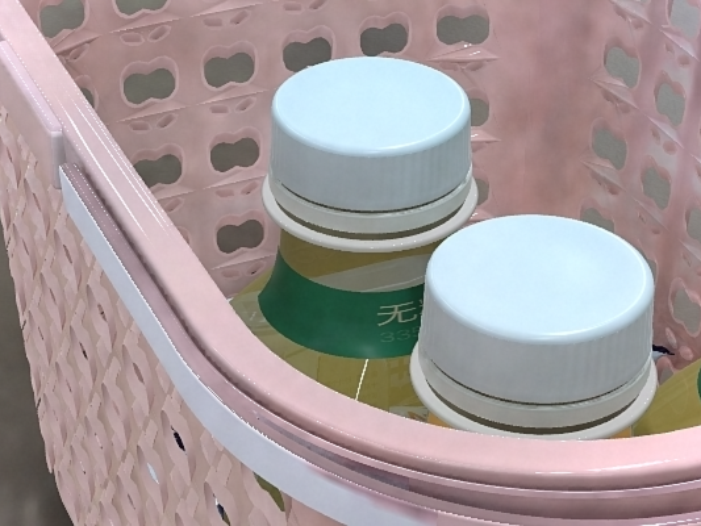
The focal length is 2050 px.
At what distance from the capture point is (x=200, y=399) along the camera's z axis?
11.64 inches

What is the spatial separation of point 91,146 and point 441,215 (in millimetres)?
73

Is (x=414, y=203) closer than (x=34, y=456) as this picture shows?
Yes

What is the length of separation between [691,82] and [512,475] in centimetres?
25.2

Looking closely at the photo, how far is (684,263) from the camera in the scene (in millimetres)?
525

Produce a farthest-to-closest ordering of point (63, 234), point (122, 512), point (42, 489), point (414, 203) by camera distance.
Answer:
point (42, 489) → point (122, 512) → point (63, 234) → point (414, 203)

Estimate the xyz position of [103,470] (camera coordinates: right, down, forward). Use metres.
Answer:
(-0.054, 0.045, 0.444)

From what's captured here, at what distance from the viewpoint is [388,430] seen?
11.08 inches

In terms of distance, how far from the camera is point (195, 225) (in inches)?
21.63

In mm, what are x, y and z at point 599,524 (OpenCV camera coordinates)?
(32, 34, 268)

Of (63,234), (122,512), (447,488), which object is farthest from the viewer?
(122,512)

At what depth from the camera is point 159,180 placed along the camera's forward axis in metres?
0.677

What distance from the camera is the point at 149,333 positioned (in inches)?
12.33

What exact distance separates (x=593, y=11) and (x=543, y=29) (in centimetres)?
1.7

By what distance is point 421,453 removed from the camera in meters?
0.278

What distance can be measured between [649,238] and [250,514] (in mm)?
236

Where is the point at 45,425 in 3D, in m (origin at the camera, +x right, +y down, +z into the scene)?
(-0.077, 0.041, 0.517)

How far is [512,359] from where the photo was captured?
327mm

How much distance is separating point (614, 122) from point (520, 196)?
42 millimetres

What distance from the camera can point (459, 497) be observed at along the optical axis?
27.5cm

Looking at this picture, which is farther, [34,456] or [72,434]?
[34,456]

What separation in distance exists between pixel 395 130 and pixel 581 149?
0.187 metres
